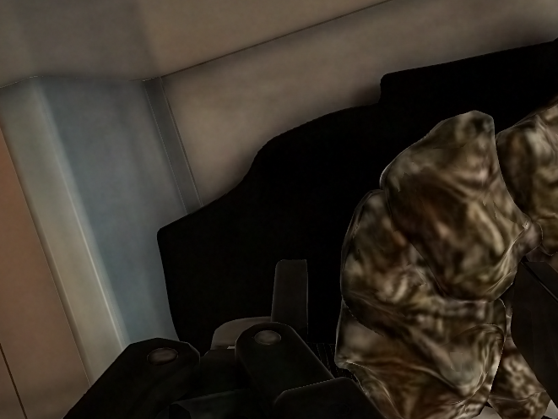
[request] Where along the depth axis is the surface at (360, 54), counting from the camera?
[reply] Roughly 9.1 inches
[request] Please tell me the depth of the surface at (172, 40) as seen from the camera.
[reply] Roughly 7.3 inches
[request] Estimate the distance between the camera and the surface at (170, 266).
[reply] Roughly 8.4 inches
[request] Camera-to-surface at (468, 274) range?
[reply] Roughly 6.8 inches
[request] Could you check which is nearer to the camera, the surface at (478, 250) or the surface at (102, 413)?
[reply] The surface at (102, 413)
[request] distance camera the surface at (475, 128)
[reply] Roughly 6.8 inches
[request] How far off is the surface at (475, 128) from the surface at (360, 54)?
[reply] Roughly 2.8 inches
